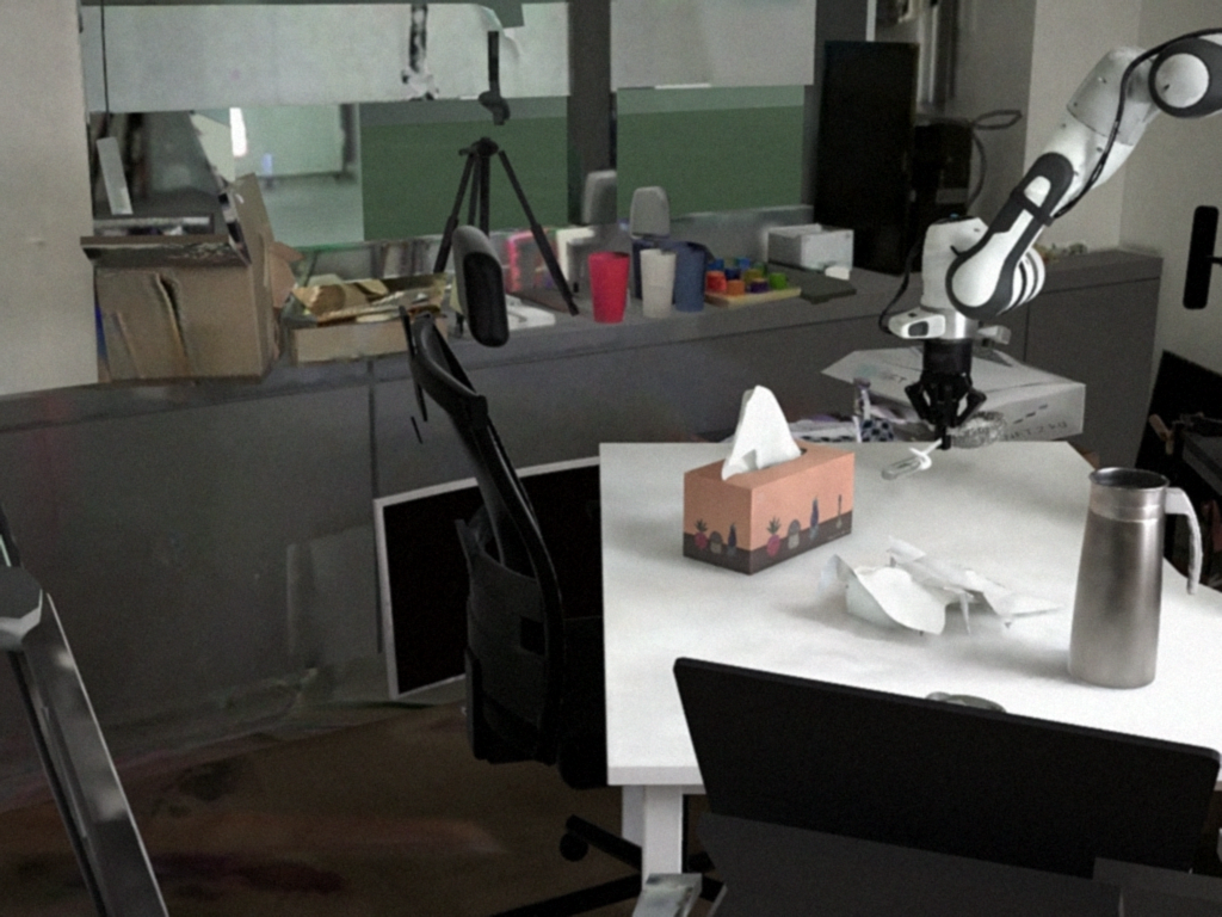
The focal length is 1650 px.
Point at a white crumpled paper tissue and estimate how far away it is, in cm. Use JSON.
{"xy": [877, 589], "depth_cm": 197.6}
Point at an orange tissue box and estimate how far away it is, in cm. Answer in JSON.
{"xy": [720, 510], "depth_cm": 218.1}
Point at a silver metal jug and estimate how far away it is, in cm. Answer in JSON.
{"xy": [1117, 648], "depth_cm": 180.8}
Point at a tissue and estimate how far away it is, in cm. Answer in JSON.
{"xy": [962, 577], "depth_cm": 205.3}
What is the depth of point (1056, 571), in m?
2.189
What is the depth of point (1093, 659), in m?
1.824
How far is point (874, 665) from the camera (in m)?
1.888
